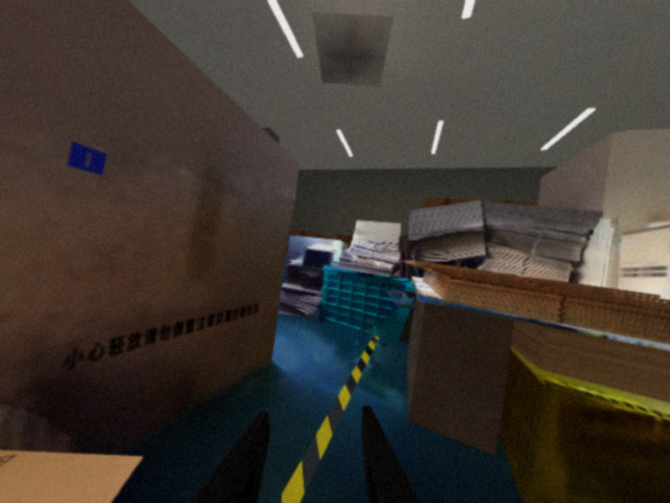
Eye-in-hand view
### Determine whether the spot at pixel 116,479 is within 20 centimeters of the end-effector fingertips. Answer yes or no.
No

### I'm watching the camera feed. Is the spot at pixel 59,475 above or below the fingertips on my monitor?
Below

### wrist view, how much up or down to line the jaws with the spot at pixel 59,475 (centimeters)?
20.8 centimeters down

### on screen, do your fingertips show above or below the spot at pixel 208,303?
Below

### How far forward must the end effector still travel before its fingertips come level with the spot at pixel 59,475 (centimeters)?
Roughly 8.5 centimeters

